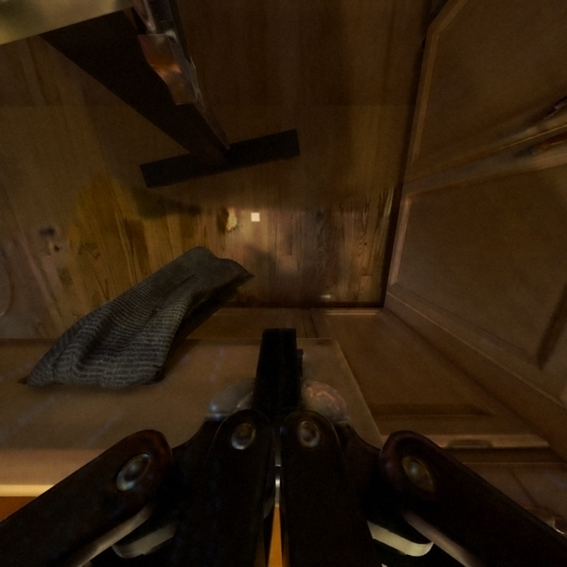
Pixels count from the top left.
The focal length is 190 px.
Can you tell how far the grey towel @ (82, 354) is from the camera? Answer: It's roughly 6.0in from the lens.
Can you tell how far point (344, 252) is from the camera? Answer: It's roughly 36.3in from the lens.
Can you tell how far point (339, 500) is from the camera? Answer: It's roughly 1.2in from the lens.
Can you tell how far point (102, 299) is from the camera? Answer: It's roughly 39.0in from the lens.
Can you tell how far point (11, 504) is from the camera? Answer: It's roughly 10.3in from the lens.
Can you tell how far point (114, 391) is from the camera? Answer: It's roughly 6.1in from the lens.
